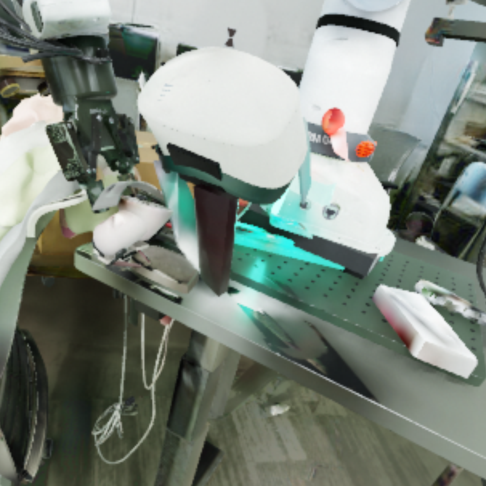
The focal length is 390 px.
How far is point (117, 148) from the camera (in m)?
0.48
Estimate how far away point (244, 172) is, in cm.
39.3
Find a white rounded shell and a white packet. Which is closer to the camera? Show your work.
White rounded shell: at (257, 162), depth ~ 37.4 cm
White packet: at (425, 336), depth ~ 41.3 cm
Compare the depths: 37.4 < 41.3
Answer: white rounded shell
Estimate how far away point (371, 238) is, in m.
0.55
